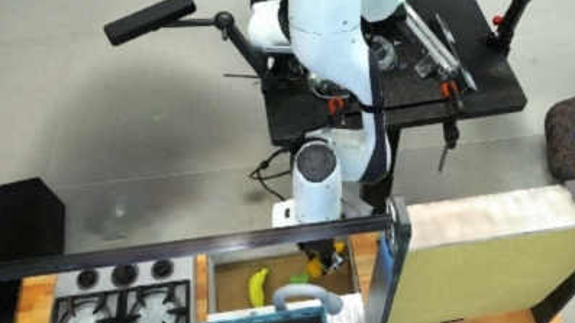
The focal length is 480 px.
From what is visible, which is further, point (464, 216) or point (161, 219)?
point (161, 219)

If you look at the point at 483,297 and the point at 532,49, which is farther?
the point at 532,49

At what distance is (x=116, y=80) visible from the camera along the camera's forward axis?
2260mm

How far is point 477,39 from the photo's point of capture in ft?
3.991

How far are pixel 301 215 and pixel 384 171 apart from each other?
0.557 feet

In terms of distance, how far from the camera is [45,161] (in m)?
2.019

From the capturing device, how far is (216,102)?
7.013 feet

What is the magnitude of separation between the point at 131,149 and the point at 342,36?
1489 mm

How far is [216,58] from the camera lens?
2.296 m

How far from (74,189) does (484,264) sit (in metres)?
1.662

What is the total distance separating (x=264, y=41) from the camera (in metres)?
1.077

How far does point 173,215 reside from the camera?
5.978ft

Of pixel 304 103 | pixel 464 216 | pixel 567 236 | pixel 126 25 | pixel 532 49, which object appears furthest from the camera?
pixel 532 49

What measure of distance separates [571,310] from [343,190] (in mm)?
1044

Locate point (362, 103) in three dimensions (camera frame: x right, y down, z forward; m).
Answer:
(0.126, -0.095, 0.801)

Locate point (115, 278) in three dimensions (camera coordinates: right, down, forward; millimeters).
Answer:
(-362, 251, 1039)

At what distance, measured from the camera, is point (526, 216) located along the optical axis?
1.827ft
